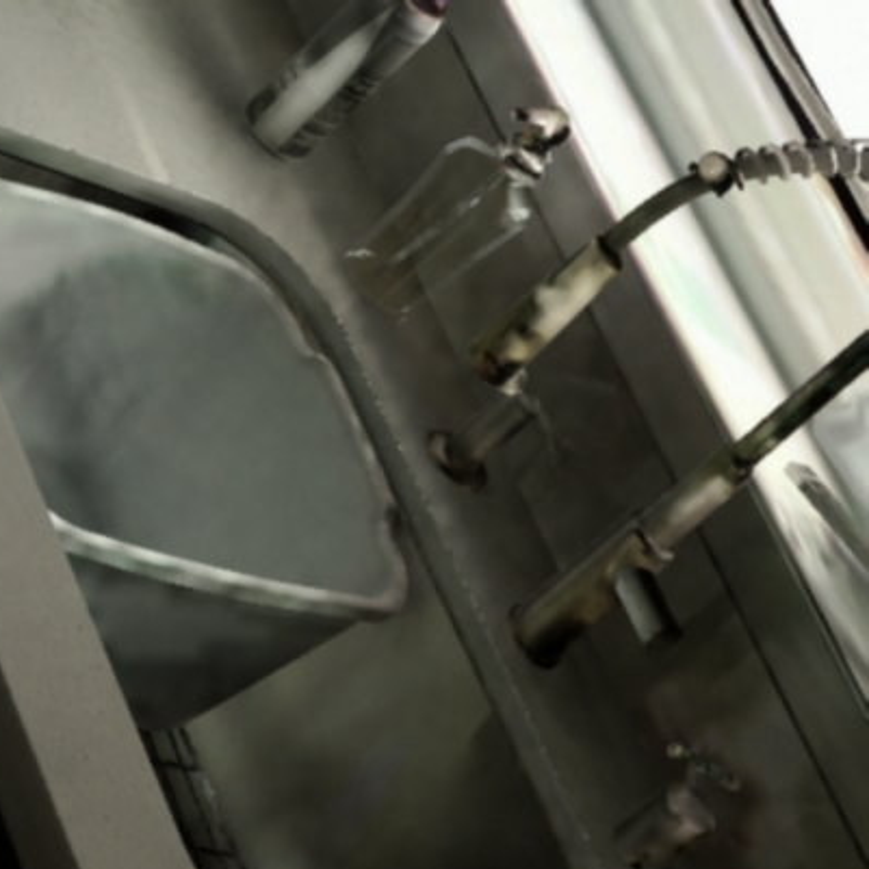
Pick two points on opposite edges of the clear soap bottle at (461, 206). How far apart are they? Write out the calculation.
Actual size ~ 19.4 cm
Edge pixels: (352, 290), (572, 121)
Size in the image = sqrt((572 - 352)**2 + (290 - 121)**2) = 277 px
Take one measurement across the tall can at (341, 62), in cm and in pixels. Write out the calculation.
Actual size ~ 5.6 cm
Edge pixels: (314, 34), (370, 92)
Size in the image = sqrt((370 - 314)**2 + (92 - 34)**2) = 81 px
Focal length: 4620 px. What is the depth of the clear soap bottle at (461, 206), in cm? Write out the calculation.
Depth = focal length * actual size / size in the image = 4620 * 19.4 / 277 = 323.6 cm
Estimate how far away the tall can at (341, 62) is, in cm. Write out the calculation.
Depth = focal length * actual size / size in the image = 4620 * 5.6 / 81 = 319.4 cm
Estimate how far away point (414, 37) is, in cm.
316.6
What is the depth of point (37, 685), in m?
2.586
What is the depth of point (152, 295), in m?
3.126
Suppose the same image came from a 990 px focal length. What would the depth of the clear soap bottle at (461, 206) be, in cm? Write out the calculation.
Depth = focal length * actual size / size in the image = 990 * 19.4 / 277 = 69.3 cm
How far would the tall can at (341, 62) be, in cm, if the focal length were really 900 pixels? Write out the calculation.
Depth = focal length * actual size / size in the image = 900 * 5.6 / 81 = 62.2 cm
